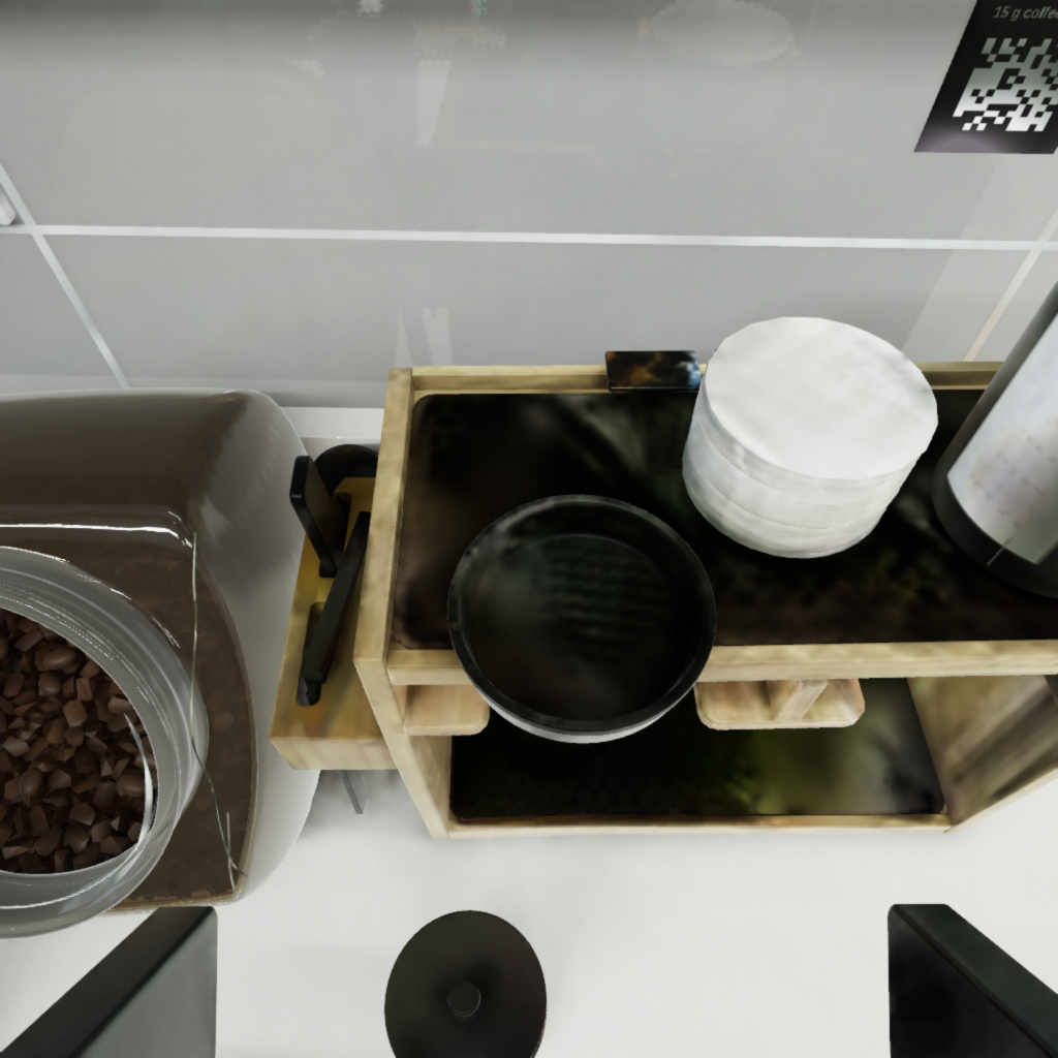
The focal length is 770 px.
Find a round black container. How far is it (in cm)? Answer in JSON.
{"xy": [611, 593], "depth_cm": 21.7}
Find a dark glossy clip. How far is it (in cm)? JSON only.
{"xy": [654, 370], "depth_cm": 26.3}
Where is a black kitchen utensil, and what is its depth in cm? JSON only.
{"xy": [328, 623], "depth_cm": 27.2}
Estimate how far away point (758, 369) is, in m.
0.221
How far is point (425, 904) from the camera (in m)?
0.353
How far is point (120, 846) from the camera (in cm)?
28.3
